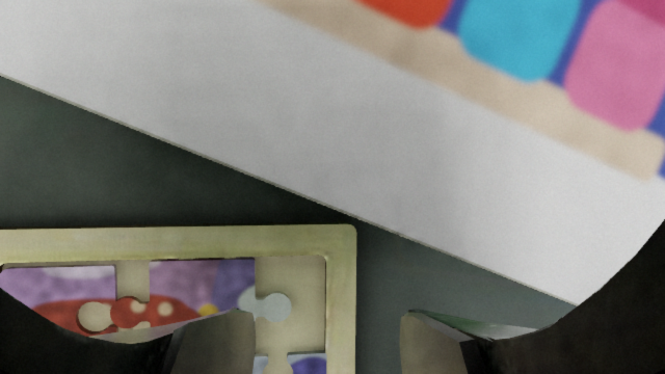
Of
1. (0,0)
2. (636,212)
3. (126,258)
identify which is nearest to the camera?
(0,0)

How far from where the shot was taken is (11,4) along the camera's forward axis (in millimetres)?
82

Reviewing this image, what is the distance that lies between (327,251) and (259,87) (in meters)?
0.070

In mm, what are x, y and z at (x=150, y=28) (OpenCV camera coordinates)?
(-32, -28, 86)

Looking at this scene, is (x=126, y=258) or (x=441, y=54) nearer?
(x=441, y=54)

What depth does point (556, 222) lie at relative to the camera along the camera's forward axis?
3.99 inches

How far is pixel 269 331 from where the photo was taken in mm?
150

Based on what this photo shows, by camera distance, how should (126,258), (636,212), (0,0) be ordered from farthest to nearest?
(126,258) → (636,212) → (0,0)

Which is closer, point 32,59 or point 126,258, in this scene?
point 32,59

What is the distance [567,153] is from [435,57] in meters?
0.034

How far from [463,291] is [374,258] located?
0.106 ft

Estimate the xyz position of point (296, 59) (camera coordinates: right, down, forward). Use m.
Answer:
(-0.007, -0.023, 0.090)

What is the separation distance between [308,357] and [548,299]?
0.272 ft

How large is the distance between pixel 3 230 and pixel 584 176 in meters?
0.145

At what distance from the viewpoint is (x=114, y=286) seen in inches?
5.49

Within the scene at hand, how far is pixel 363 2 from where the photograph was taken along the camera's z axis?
0.091 metres

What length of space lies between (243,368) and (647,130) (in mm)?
101

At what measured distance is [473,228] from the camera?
99mm

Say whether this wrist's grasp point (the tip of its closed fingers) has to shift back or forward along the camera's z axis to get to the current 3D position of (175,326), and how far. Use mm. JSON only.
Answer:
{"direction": "back", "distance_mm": 38}

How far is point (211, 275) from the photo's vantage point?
0.143m

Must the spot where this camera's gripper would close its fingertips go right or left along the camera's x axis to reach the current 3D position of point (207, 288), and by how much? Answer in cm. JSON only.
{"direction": "left", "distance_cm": 3.4}

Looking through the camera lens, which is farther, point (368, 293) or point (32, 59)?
point (368, 293)

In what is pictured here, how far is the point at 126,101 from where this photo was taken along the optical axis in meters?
0.087

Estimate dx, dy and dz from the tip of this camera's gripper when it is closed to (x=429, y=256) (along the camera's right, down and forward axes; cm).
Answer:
(3.3, -0.7, 3.8)

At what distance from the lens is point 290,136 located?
9.1 centimetres

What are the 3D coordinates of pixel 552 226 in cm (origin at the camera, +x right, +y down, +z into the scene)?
(4.5, 0.8, 10.1)

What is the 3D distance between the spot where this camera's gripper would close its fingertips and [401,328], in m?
0.020
